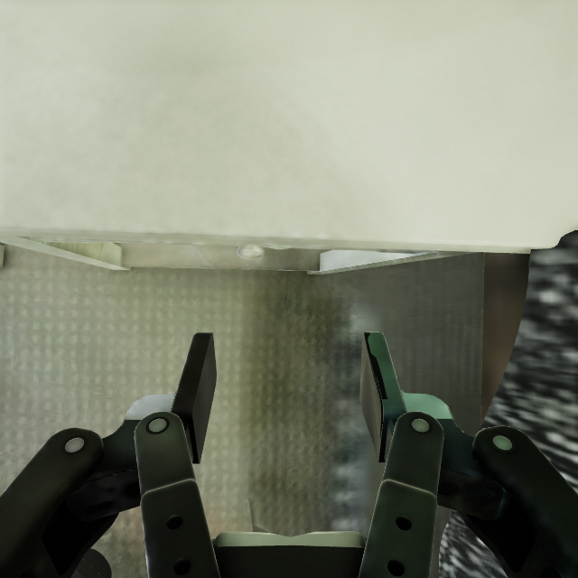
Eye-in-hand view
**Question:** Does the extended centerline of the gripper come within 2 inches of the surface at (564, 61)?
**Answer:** no

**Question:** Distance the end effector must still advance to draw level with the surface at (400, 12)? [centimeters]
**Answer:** Roughly 1.8 centimeters ahead of the tips.

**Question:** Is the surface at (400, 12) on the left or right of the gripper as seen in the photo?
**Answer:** Confirmed: right.

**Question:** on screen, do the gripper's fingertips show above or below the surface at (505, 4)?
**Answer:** The gripper's fingertips appear below the surface at (505, 4) in the frame.

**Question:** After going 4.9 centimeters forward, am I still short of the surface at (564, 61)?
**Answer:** no

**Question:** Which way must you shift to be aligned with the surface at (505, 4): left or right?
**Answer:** For the surface at (505, 4), it's right.

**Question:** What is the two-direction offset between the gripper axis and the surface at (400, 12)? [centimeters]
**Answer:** It's 3.0 centimeters right and 10.2 centimeters up in the gripper's frame.

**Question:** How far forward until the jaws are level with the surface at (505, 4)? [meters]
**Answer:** 0.026 meters ahead.

